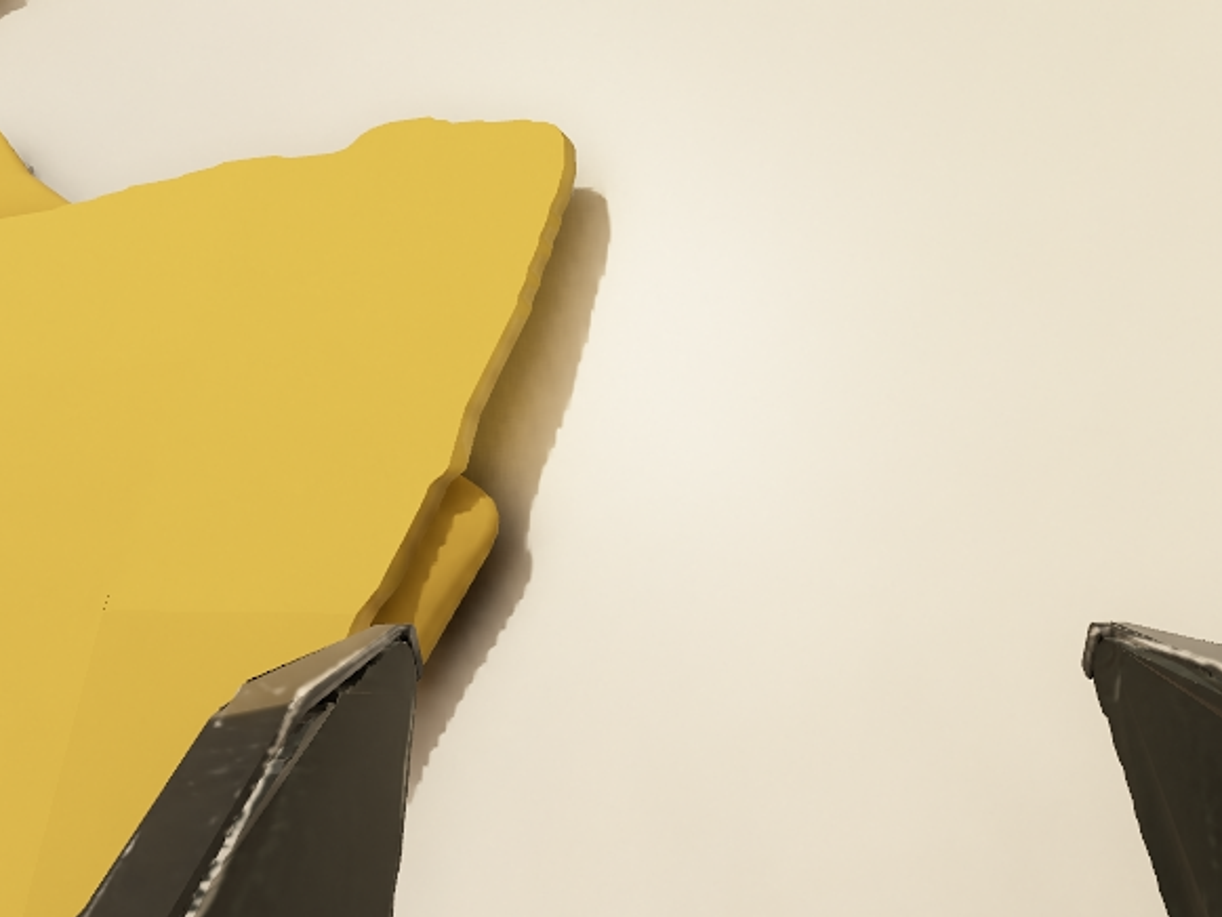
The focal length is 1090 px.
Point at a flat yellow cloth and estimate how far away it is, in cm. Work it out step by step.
Position in the image: (470, 524)
Endpoints: (414, 553), (469, 584)
Size in the image = sqrt((469 - 414)^2 + (584 - 553)^2) = 63 px
Physical size: about 1.2 cm
Depth = focal length * physical size / size in the image = 1090 * 1.2 / 63 = 20.8 cm
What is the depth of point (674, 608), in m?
0.20
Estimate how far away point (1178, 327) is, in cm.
19.2
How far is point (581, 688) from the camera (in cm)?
20.1
